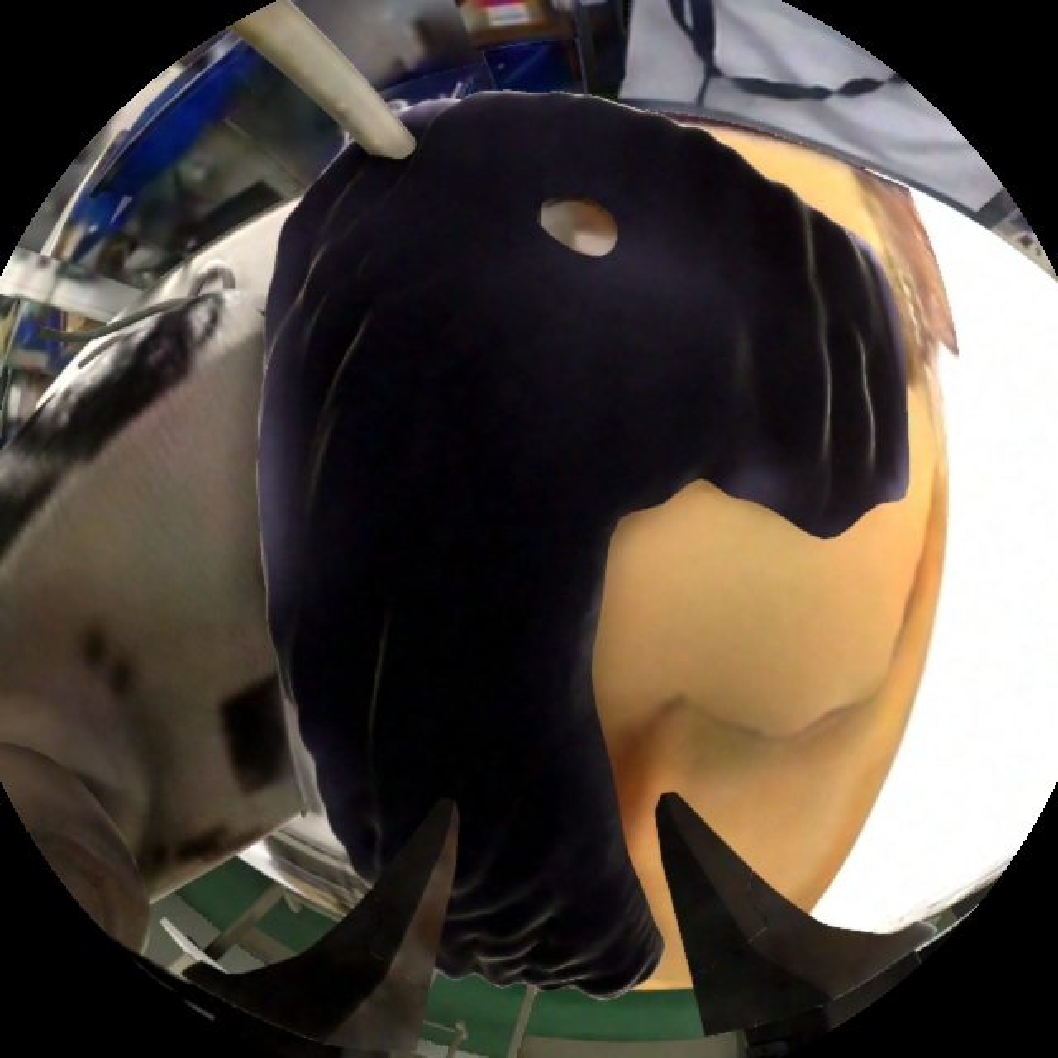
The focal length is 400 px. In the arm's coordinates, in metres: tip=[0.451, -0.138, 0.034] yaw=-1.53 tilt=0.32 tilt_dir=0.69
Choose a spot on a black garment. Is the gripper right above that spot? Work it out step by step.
Black garment: at (437, 569)
Where the gripper would land: (571, 752)
Offset right in the image: about -0.040 m
Offset up in the image: about 0.063 m
Image right, in the arm's axes = (cos(yaw), sin(yaw)) = (cos(-1.53), sin(-1.53)) = (0.041, -0.999)
Image up, in the arm's axes = (-sin(yaw), cos(yaw)) = (0.999, 0.041)
Move = offset right * image right + offset up * image up = -0.040 * (0.041, -0.999) + 0.063 * (0.999, 0.041) = (0.061, 0.043) m
New position = tip + move = (0.451, -0.138) + (0.061, 0.043) = (0.512, -0.095) m
Distance to move = sqrt(0.061^2 + 0.043^2) = 0.075 m
Lined up (within 0.02 m)? 0.075 >= 0.02, so no
